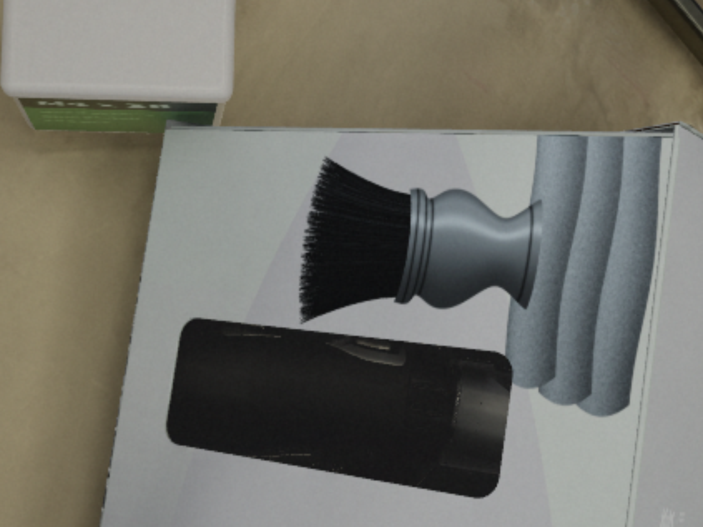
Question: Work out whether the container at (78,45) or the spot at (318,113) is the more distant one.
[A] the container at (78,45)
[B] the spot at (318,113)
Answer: B

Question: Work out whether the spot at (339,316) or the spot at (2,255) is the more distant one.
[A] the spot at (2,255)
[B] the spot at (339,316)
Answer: A

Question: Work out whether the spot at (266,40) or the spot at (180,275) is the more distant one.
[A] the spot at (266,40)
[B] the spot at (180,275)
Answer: A

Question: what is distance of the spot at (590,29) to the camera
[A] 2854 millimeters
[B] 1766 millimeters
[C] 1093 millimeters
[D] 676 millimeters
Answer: D

